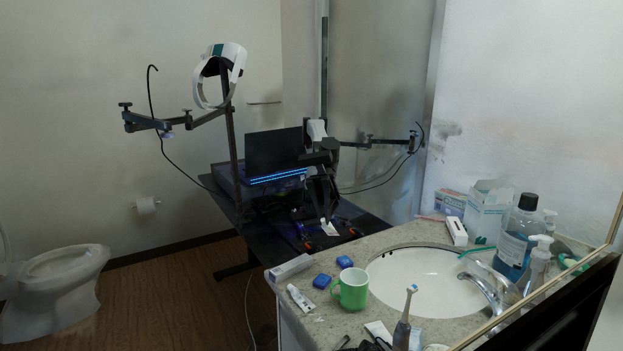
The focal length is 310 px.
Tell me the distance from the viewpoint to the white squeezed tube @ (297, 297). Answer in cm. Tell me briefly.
It's roughly 83.2 centimeters from the lens.

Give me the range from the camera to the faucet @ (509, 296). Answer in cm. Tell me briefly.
The camera is 72.5 centimeters from the faucet @ (509, 296).

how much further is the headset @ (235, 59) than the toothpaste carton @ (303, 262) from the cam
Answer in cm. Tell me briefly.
Around 18.8 centimeters deeper.

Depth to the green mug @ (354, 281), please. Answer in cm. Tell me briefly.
It's about 84.5 centimeters away.

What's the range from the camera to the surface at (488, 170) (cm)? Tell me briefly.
I'd estimate 121.6 centimeters.

